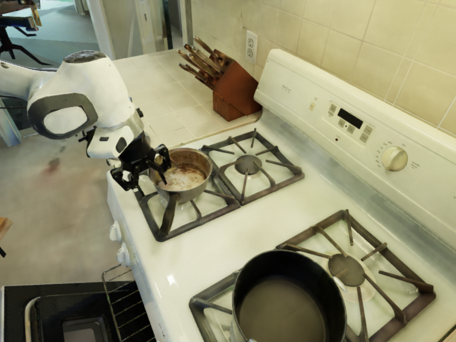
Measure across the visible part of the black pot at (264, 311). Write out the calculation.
Actual size ~ 19.1 cm
Edges: (232, 303), (344, 305)
Size in pixels = sqrt((344 - 232)**2 + (305 - 303)**2) = 112 px
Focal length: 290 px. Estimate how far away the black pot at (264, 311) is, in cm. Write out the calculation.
Depth = focal length * actual size / size in pixels = 290 * 19.1 / 112 = 49.5 cm
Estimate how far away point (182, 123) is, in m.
1.04
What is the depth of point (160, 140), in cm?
96.6
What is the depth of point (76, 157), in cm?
228.4
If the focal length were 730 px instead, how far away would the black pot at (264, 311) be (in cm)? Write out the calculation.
Depth = focal length * actual size / size in pixels = 730 * 19.1 / 112 = 124.5 cm
